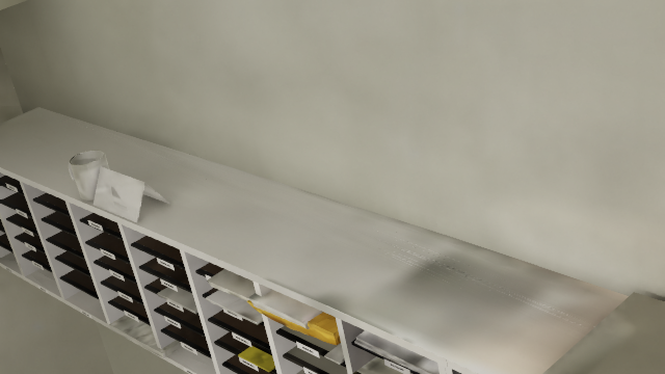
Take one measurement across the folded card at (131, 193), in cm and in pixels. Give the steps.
True span ≈ 10.0 cm
Edges: (122, 217), (137, 179)
Span in pixels = √((137 - 122)² + (217 - 179)²) = 41 px
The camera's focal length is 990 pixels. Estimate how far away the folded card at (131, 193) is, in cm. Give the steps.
Distance = focal length · true span / span in pixels = 990 · 10.0 / 41 = 241.5 cm
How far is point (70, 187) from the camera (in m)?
2.543
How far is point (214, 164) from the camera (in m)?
2.507
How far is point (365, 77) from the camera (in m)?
1.955
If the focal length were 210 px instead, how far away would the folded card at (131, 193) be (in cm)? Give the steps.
Distance = focal length · true span / span in pixels = 210 · 10.0 / 41 = 51.2 cm
